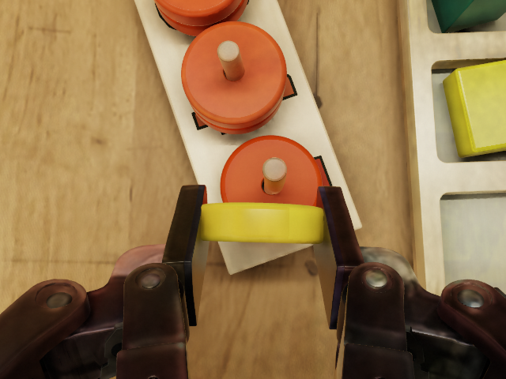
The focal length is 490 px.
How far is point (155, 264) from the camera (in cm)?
10.9
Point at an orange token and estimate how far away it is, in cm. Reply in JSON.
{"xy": [221, 103], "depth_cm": 16.9}
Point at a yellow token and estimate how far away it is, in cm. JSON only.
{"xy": [217, 228], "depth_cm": 12.6}
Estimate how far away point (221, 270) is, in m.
0.197
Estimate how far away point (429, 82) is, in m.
0.188
